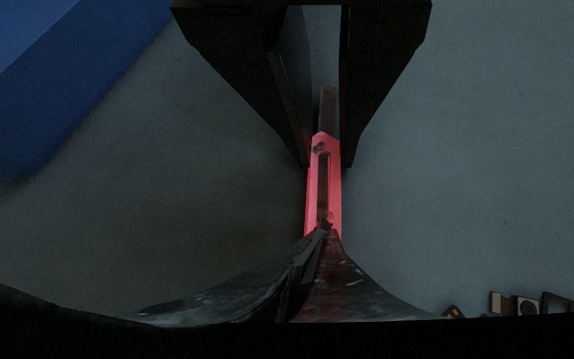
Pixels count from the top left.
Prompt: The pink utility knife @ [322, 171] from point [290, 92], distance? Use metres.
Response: 0.047 metres.

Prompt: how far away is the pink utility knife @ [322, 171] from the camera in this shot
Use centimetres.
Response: 13.5 centimetres.

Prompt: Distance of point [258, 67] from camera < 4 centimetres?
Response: No.

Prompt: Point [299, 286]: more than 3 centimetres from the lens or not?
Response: Yes.

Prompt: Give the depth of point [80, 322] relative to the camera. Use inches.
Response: 0.7 inches.

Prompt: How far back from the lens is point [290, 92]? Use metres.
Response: 0.101 metres.

